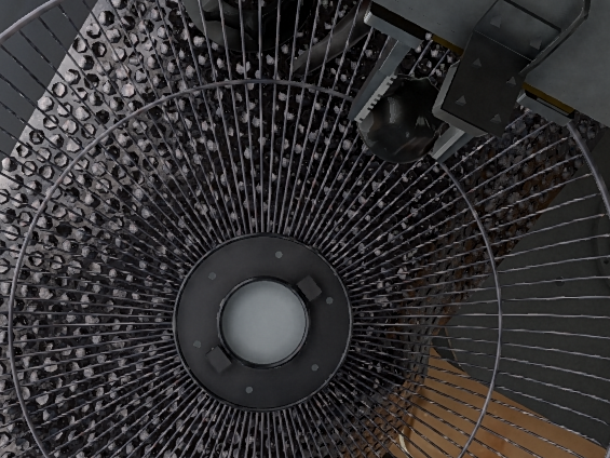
point-to-point distance the surface at (260, 411)–the surface at (200, 241): 11 cm
the surface at (200, 241) depth from viewpoint: 44 cm
the surface at (98, 441) camera depth: 44 cm
the surface at (465, 219) distance from viewpoint: 49 cm
distance camera to the surface at (601, 347): 86 cm
depth at the surface at (296, 119): 45 cm
